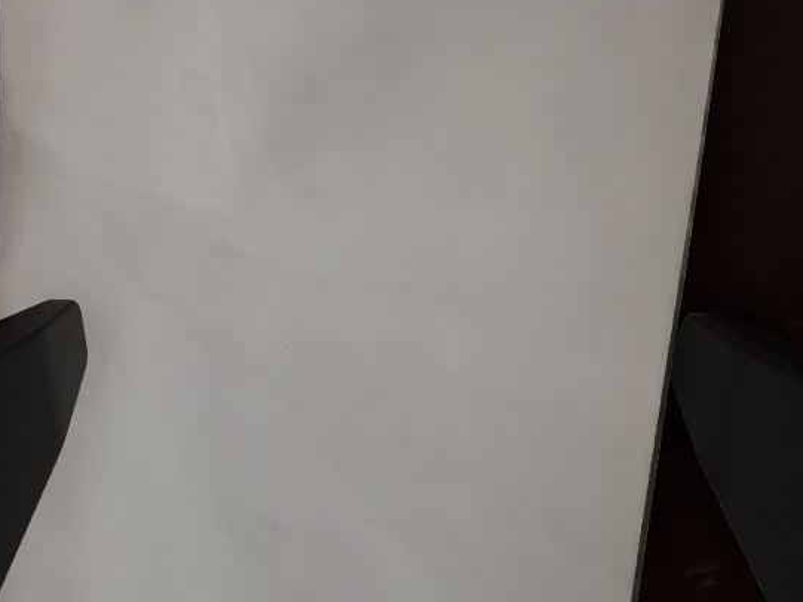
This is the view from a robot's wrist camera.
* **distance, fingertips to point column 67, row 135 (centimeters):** 7
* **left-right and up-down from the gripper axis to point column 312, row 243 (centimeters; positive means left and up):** (1, 1)
